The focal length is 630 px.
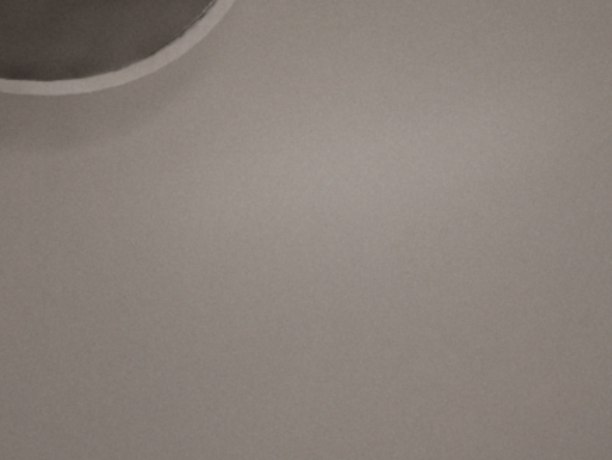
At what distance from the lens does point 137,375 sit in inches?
8.95

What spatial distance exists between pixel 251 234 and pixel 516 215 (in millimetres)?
109

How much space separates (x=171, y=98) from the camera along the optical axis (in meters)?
0.213

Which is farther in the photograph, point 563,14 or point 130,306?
point 563,14

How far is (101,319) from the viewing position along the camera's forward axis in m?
0.220

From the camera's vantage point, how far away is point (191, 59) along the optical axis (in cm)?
21.2

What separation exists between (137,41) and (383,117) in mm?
94

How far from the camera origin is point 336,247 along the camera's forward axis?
240 millimetres

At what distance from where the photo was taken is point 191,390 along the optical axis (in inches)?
9.21

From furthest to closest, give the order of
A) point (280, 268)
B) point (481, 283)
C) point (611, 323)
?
point (611, 323)
point (481, 283)
point (280, 268)

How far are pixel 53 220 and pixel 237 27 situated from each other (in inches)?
3.56

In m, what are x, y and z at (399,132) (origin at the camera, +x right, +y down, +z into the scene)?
(0.035, -0.037, 0.238)

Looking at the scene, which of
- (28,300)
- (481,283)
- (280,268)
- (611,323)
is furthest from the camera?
(611,323)

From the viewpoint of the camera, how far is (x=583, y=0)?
0.819 feet

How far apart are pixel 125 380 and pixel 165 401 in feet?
0.055

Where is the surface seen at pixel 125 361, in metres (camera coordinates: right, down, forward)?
(-0.064, 0.046, 0.225)

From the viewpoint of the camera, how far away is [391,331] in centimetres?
25.3

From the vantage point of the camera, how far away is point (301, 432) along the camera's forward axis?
0.250m

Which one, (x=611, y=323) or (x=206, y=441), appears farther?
(x=611, y=323)

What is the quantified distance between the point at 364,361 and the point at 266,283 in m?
0.051

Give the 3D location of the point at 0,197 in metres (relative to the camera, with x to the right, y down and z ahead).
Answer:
(-0.100, -0.011, 0.204)

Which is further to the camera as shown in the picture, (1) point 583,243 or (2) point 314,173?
(1) point 583,243

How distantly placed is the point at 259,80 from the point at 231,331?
0.300ft
